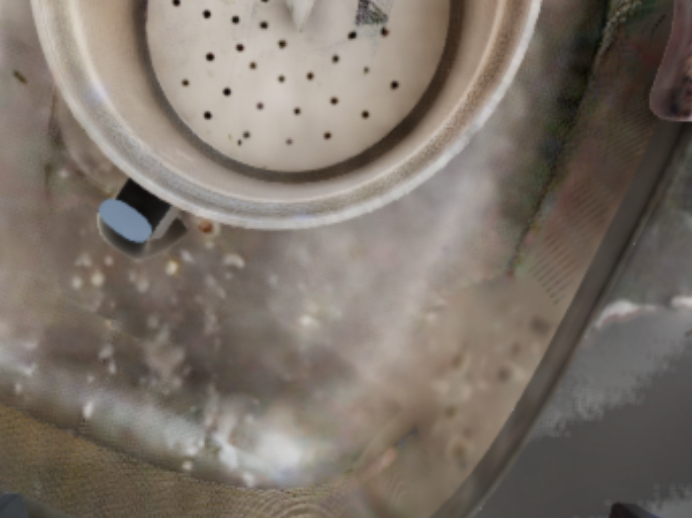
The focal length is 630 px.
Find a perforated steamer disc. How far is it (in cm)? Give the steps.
Pixel: (241, 33)
Edges: (146, 30), (446, 30)
Size in the image = 446 - 146 = 300 px
Actual size ≈ 11.8 cm
Distance from the camera = focal length × actual size / size in the image = 630 × 11.8 / 300 = 24.8 cm
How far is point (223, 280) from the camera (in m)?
0.341
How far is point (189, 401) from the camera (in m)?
0.354
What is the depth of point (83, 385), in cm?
35.1
